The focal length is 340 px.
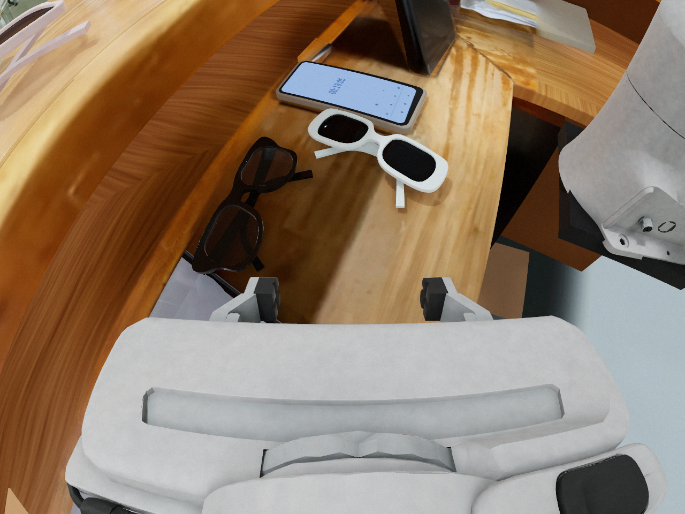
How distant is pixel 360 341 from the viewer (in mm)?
123

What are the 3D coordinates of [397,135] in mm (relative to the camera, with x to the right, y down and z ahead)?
(57, -126, 337)

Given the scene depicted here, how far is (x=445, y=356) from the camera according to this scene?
0.380 ft

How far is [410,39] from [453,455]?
467 mm

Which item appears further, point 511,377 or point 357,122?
point 357,122

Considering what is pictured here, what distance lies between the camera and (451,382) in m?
0.106

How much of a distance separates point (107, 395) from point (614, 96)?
0.421 meters

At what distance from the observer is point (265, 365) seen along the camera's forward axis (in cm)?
11.3

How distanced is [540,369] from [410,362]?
4.9 cm

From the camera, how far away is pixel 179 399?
0.329 ft

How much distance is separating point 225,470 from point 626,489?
106mm

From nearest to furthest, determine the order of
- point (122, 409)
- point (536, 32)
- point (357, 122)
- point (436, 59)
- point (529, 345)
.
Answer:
point (122, 409) < point (529, 345) < point (357, 122) < point (436, 59) < point (536, 32)

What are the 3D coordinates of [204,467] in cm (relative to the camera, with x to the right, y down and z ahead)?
(-3.8, 5.8, 7.7)

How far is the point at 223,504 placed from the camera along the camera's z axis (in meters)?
0.058

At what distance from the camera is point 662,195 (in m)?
0.221

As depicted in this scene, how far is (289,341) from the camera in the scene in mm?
123

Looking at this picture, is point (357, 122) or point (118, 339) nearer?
point (118, 339)
